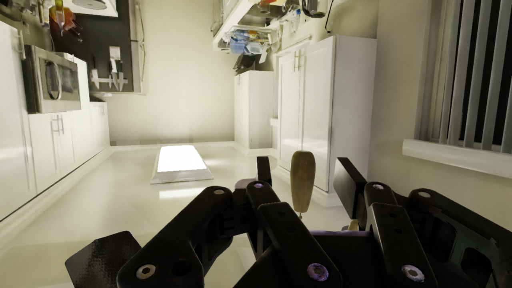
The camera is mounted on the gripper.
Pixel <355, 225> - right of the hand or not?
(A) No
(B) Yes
B
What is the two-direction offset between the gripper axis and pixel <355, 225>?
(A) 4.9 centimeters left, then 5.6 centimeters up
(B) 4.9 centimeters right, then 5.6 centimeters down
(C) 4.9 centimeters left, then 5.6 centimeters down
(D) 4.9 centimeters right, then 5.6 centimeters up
B
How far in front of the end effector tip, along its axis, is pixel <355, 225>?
1.8 centimeters
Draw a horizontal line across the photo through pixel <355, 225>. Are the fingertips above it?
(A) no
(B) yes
B
